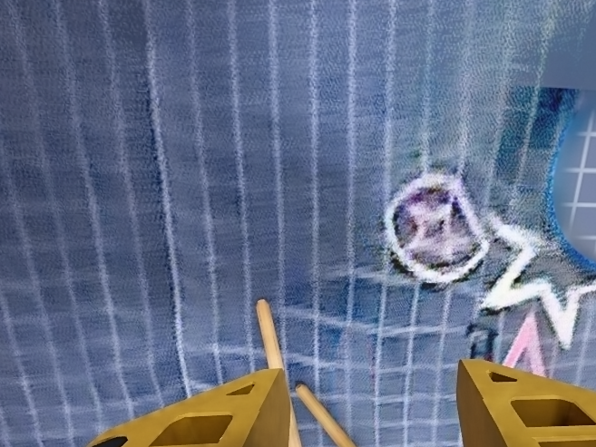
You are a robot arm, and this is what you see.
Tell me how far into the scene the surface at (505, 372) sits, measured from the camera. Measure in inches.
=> 2.8 inches from the camera.
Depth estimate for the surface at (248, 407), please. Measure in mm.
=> 71 millimeters from the camera.
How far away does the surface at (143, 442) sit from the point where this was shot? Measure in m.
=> About 0.064 meters from the camera.
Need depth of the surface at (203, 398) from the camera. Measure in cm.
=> Estimated at 7.7 centimeters.
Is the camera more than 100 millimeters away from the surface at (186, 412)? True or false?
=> false
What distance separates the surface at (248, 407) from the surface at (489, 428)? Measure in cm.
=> Best guess: 4.2 centimeters.
